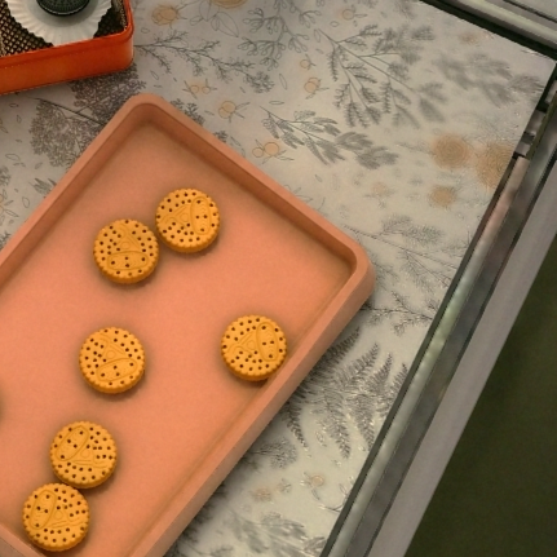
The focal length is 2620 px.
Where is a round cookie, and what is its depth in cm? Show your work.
Location: (54, 509)
Endpoints: (21, 516), (90, 516)
Apparent size = 90 - 21 = 69 px
Physical size ≈ 5.0 cm
Distance from the camera = focal length × physical size / apparent size = 2620 × 5.0 / 69 = 189.9 cm
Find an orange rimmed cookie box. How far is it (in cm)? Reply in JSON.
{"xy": [7, 78], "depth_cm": 202.3}
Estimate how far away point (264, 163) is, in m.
2.023
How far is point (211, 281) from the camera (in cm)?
197.2
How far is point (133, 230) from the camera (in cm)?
197.4
